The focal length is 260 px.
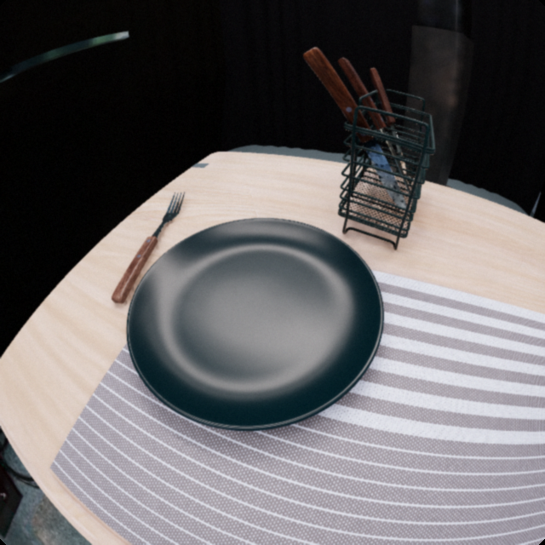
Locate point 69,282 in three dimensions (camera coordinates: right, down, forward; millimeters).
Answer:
(-262, 13, 268)

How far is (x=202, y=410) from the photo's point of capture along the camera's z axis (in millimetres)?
145

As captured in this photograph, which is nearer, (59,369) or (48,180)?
(59,369)

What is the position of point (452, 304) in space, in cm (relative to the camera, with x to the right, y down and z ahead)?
(17.5, 3.1, 21.2)

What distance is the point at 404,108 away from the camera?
30.4 centimetres

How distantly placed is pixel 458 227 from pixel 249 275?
0.965ft

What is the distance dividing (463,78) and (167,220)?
2.481 ft

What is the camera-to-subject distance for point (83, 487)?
4.39 inches

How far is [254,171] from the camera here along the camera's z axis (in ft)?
1.42

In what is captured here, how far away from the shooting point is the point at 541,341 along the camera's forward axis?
0.538 ft

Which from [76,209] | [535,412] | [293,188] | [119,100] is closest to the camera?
[535,412]

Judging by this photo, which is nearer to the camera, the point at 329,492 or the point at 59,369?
the point at 329,492

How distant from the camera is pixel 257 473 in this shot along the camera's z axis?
5.25 inches

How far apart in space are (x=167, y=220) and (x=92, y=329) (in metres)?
0.18

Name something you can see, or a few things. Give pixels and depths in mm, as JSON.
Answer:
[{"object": "knife", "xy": [346, 106], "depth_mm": 190}, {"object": "black round plate", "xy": [268, 359], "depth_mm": 182}, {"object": "fork", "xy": [146, 250], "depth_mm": 281}, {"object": "black wire utensil holder", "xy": [402, 142], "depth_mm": 186}]

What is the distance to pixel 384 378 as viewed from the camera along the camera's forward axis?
0.17m

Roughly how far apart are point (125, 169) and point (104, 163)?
16.2 cm

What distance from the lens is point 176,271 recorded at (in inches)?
9.66
